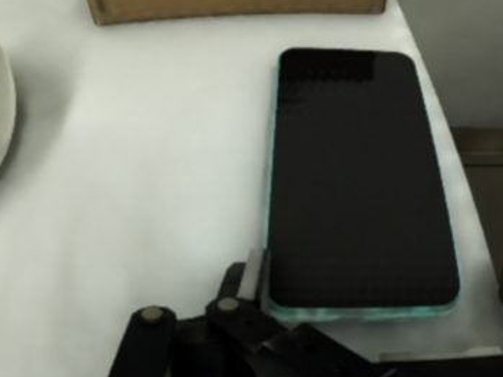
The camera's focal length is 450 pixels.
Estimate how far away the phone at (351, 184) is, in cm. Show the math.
True size ≈ 7.0 cm
Edge pixels: (267, 184), (444, 184)
Apparent size = 444 - 267 = 177 px
Depth = focal length × true size / apparent size = 450 × 7.0 / 177 = 17.8 cm
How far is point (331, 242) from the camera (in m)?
0.155
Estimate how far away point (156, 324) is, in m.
0.099
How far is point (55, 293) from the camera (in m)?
0.154
